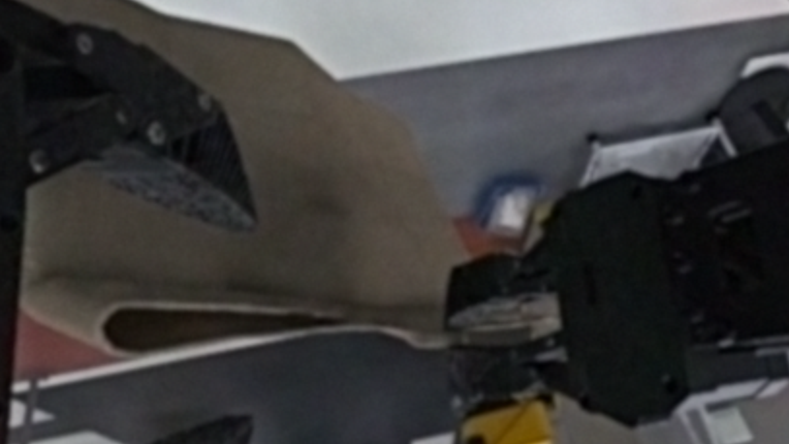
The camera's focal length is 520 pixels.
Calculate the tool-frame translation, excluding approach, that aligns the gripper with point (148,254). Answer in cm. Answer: Go 8.8 cm left and 3.6 cm up.
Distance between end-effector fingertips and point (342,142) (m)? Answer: About 0.298 m from point (342,142).
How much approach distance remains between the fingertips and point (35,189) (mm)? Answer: 27 mm more.
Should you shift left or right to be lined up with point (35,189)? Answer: Left for point (35,189).
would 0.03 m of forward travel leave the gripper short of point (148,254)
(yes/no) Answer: yes
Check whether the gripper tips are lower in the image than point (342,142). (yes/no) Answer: Yes.
